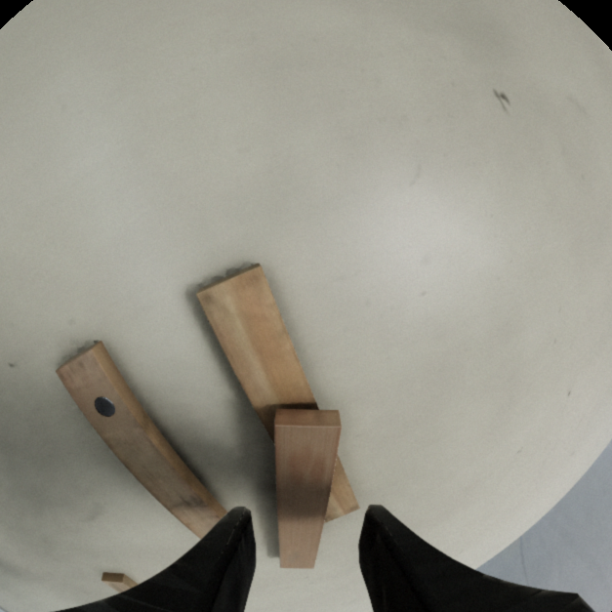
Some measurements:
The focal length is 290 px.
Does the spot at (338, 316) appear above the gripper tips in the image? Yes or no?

yes

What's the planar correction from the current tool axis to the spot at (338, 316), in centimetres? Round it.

right 1 centimetre / up 7 centimetres

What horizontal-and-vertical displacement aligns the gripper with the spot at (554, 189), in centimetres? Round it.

right 12 centimetres / up 13 centimetres

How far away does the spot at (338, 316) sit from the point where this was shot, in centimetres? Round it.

9 centimetres

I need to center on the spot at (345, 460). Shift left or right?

right

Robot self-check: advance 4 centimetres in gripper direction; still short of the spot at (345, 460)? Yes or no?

no

